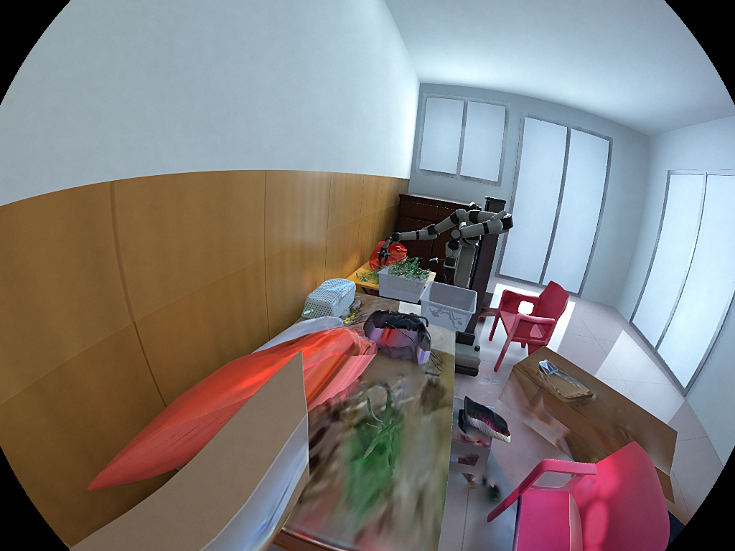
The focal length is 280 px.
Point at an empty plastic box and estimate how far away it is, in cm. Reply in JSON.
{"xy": [455, 300], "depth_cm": 159.0}
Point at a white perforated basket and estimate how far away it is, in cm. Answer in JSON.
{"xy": [327, 305], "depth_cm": 133.4}
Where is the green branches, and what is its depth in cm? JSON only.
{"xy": [404, 265], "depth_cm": 172.9}
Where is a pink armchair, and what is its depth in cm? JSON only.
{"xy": [551, 303], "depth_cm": 189.6}
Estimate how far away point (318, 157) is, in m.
1.307
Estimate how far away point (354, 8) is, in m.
1.144
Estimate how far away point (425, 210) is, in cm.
328.0
